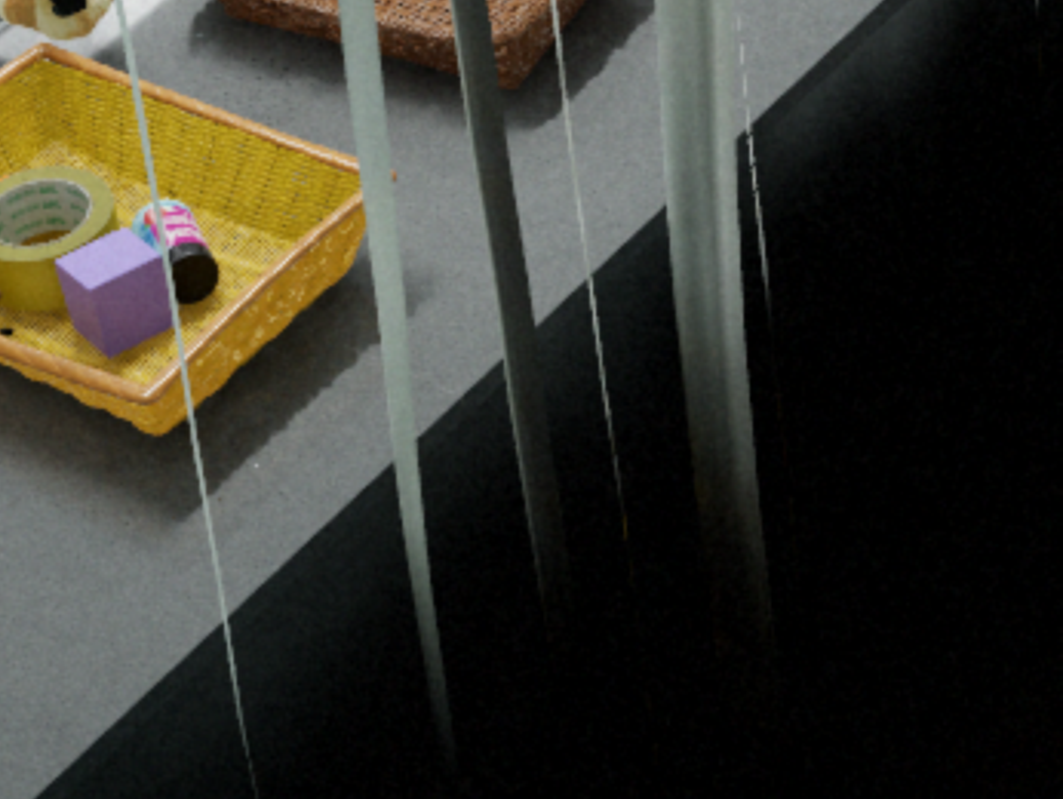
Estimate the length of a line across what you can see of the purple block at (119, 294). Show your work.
Actual size ≈ 7.6 cm
Edges: (95, 242), (141, 340)
Size in pixels = √((141 - 95)² + (340 - 242)²) = 108 px
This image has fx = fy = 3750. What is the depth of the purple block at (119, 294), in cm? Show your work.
Depth = focal length × actual size / size in pixels = 3750 × 7.6 / 108 = 263.9 cm
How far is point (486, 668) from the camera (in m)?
2.647
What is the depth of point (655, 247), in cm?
265.1
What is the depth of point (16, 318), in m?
2.634
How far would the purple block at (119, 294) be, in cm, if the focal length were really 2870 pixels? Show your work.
Depth = focal length × actual size / size in pixels = 2870 × 7.6 / 108 = 202.0 cm
